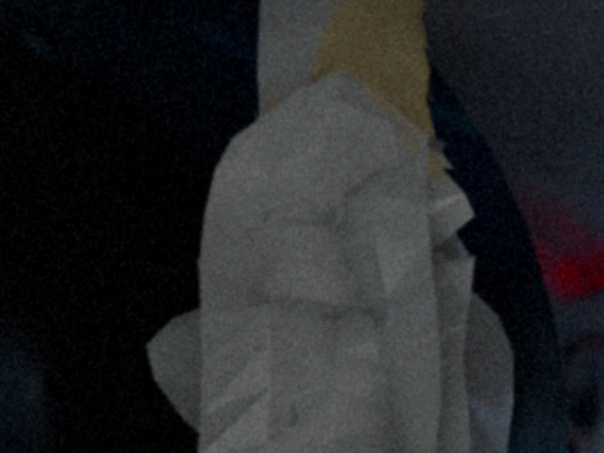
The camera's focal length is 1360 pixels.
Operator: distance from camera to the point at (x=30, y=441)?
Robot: Around 0.250 m.
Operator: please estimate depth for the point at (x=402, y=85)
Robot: Looks like 0.125 m.
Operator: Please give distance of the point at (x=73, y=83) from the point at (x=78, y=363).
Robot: They're about 0.055 m apart.
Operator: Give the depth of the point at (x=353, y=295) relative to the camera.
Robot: It's 0.093 m away.
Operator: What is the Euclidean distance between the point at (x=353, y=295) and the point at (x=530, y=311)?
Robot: My estimate is 0.099 m.
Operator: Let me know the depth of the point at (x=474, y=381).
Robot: About 0.106 m from the camera.
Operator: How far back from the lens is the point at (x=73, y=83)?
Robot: I'd say 0.267 m.
